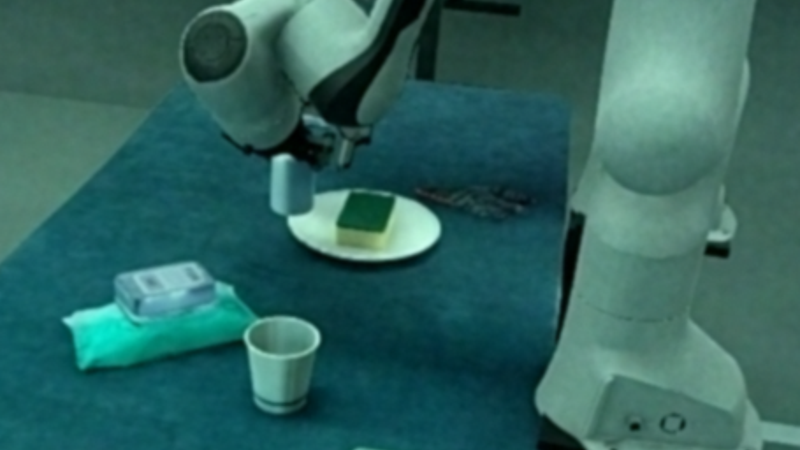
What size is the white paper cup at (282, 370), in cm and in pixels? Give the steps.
Physical size ≈ 9.7 cm
Endpoints: (282, 318), (282, 412)
Apparent size = 412 - 318 = 94 px
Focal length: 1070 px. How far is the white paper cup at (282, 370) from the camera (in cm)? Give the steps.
Distance = focal length * physical size / apparent size = 1070 * 9.7 / 94 = 110.4 cm
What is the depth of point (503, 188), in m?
1.55
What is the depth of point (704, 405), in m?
1.01
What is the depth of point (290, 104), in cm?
112.7
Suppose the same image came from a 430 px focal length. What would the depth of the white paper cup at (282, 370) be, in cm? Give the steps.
Distance = focal length * physical size / apparent size = 430 * 9.7 / 94 = 44.4 cm
